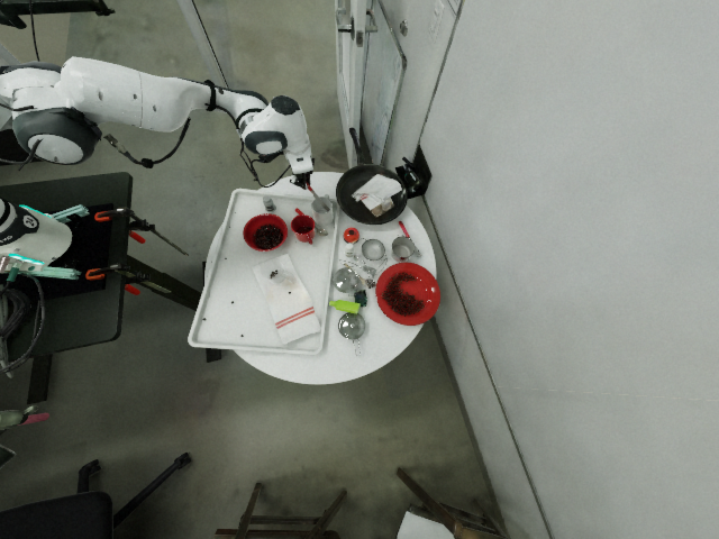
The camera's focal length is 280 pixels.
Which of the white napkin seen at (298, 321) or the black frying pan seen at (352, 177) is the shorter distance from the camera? the white napkin
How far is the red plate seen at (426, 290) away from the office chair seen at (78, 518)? around 149 cm
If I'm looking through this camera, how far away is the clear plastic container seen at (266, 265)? around 108 cm
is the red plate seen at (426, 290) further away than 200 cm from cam no
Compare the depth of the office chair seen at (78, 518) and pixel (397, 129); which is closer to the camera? the office chair seen at (78, 518)
